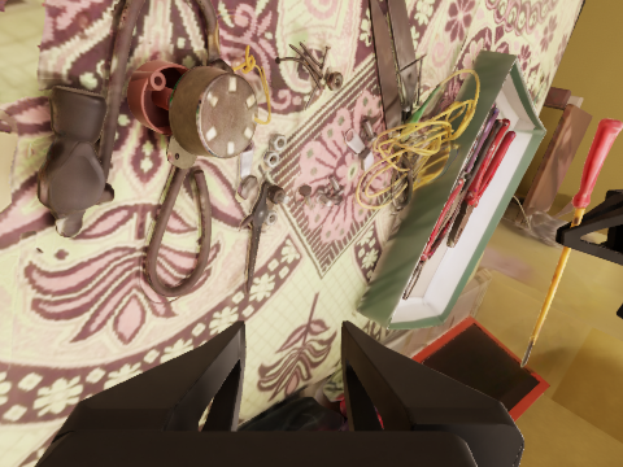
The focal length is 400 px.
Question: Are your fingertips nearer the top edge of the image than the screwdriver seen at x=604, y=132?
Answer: no

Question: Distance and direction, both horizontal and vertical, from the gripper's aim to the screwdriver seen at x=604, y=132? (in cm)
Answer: right: 27.8 cm, then up: 4.2 cm

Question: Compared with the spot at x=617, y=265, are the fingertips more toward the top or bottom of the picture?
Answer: bottom

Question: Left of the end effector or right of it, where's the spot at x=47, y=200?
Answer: left

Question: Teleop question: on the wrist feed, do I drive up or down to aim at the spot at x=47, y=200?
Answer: up

